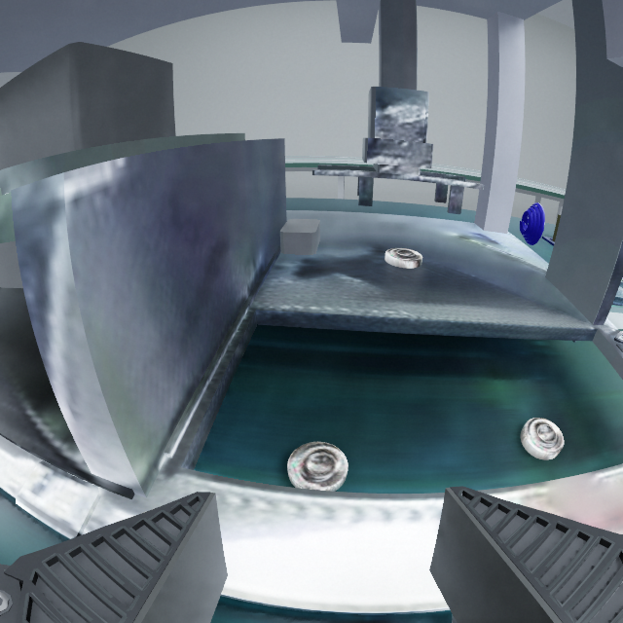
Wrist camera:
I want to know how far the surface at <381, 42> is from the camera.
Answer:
27.0 cm
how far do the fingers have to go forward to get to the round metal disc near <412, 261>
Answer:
20.4 cm
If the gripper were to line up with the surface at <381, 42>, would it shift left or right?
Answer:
right
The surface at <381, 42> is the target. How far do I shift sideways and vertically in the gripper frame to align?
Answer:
right 7.5 cm / up 36.7 cm
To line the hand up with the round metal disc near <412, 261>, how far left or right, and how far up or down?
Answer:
right 8.4 cm / up 10.4 cm
